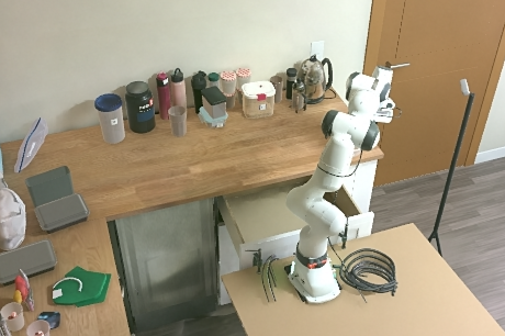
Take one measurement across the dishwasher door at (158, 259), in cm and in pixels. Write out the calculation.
True size ≈ 42.0 cm
Endpoints: (124, 267), (215, 247)
Apparent size = √((215 − 124)² + (267 − 247)²) = 93 px
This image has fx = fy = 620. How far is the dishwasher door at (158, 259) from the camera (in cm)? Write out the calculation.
Distance = focal length × true size ÷ apparent size = 620 × 42.0 ÷ 93 = 280.0 cm
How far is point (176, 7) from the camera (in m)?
2.794
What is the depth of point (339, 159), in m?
2.207
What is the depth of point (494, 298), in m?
3.370
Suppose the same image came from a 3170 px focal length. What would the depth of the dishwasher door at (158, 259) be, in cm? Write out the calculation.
Distance = focal length × true size ÷ apparent size = 3170 × 42.0 ÷ 93 = 1431.6 cm
